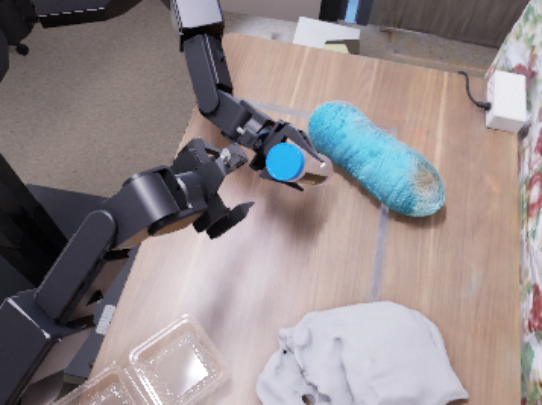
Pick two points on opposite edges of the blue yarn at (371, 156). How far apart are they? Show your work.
Actual size ≈ 32.2 cm
Endpoints: (311, 113), (441, 207)
Size in pixels = √((441 - 311)² + (207 - 113)²) = 160 px
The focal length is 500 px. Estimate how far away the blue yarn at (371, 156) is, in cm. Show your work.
Depth = focal length × actual size / size in pixels = 500 × 32.2 / 160 = 100.6 cm
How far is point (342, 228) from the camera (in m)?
1.01
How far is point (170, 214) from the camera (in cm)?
60.2
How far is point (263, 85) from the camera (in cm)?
119.6
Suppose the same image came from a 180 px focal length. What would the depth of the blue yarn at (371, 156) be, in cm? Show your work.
Depth = focal length × actual size / size in pixels = 180 × 32.2 / 160 = 36.2 cm
